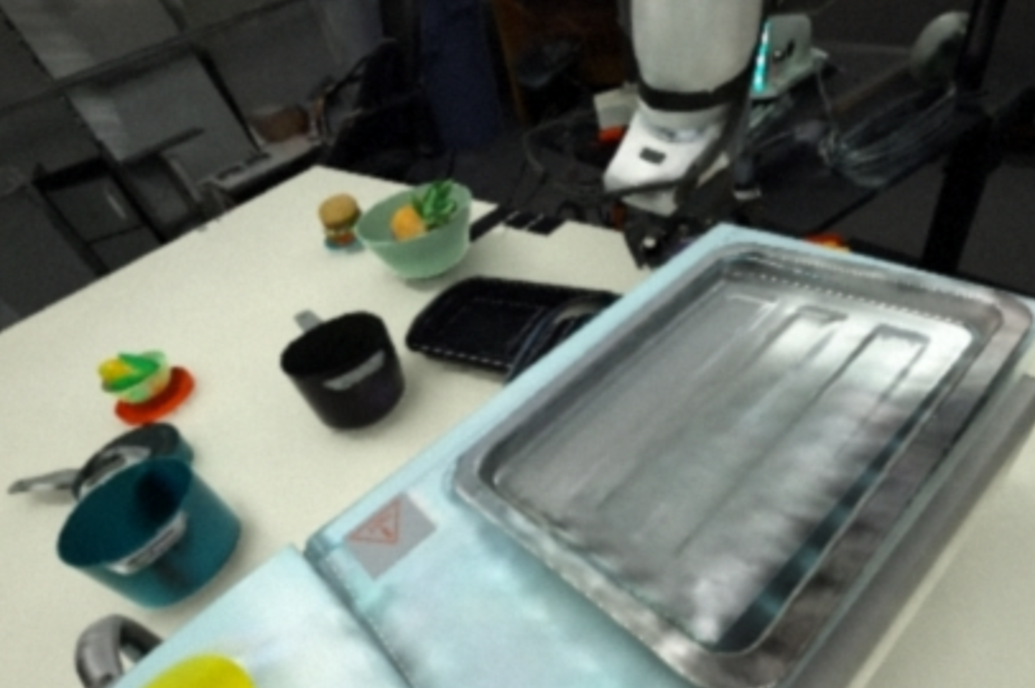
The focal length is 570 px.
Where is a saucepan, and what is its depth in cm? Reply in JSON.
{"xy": [358, 347], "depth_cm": 66.3}
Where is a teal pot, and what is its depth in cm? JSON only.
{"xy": [174, 538], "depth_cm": 45.0}
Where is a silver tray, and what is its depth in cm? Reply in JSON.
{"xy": [625, 508], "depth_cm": 23.6}
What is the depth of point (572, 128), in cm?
89.7
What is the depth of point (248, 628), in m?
0.225
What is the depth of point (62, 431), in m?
0.744
